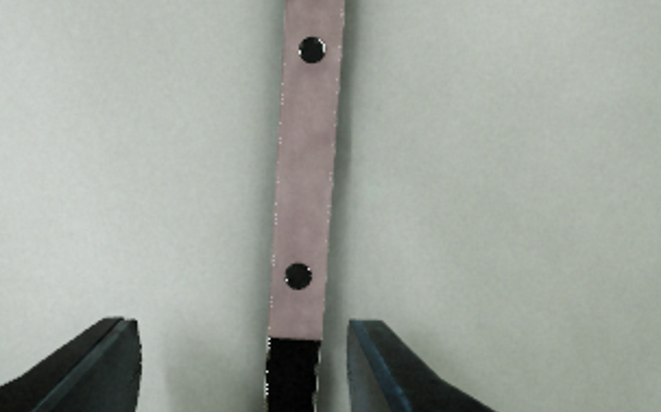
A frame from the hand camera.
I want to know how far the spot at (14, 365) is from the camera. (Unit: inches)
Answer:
~6.6 in
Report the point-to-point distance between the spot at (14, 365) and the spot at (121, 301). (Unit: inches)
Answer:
~1.1 in
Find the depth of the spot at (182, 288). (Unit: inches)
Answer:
~6.7 in
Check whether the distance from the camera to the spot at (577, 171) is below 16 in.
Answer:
yep
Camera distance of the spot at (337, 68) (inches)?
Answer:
~6.5 in
